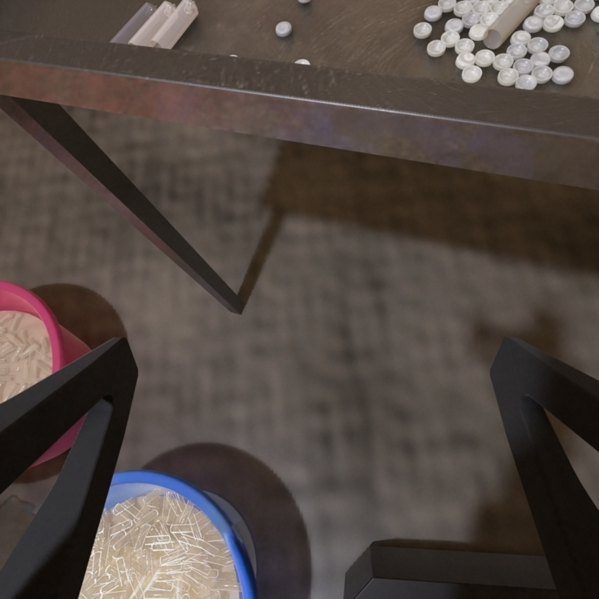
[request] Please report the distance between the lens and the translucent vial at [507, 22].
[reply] 26.2 centimetres
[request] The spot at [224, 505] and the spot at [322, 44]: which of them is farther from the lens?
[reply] the spot at [224, 505]
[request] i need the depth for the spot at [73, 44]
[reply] 28.2 centimetres
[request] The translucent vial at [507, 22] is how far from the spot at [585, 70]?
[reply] 6.1 centimetres
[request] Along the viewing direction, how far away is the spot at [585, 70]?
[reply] 25.9 centimetres
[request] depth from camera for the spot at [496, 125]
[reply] 21.3 centimetres
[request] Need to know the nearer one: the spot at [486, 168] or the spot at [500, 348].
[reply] the spot at [500, 348]
